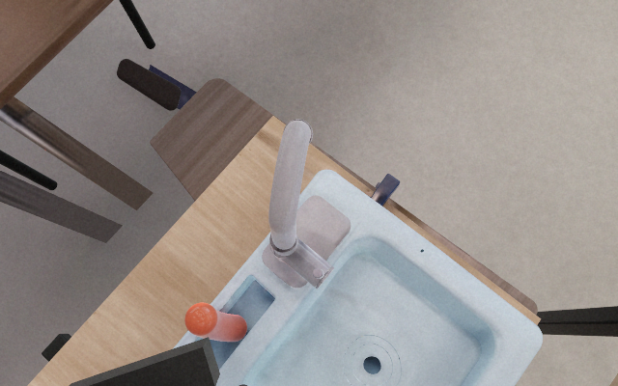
camera range to the grey faucet spout at (287, 161):
330 mm
spatial distance the surface at (469, 317) to the blue clamp at (378, 196):
155 mm
measured depth of the surface at (321, 356):
504 mm
the blue clamp at (378, 196) distance to camera:
535 mm
